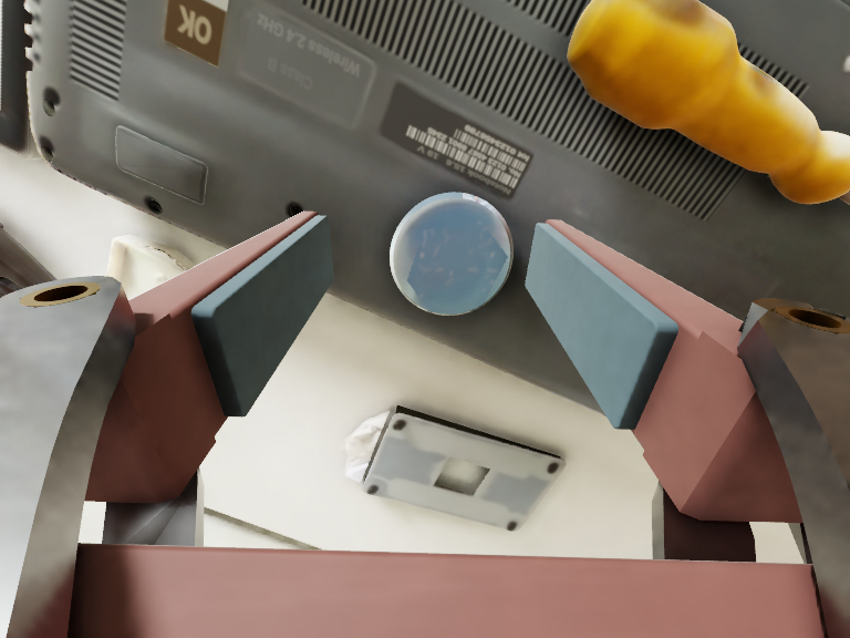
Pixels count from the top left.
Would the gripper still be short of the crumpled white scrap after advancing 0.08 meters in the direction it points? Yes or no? No.
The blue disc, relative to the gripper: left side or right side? Right.
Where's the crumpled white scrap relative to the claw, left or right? Left.
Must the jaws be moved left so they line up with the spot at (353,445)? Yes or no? Yes.
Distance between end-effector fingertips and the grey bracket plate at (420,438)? About 0.121 meters.
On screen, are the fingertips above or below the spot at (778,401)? Above.
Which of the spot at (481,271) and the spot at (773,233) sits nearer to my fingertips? The spot at (481,271).
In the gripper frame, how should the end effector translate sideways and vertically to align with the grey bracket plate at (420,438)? 0.005 meters left / 0.117 meters down.
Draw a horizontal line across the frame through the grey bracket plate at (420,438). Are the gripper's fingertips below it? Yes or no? No.
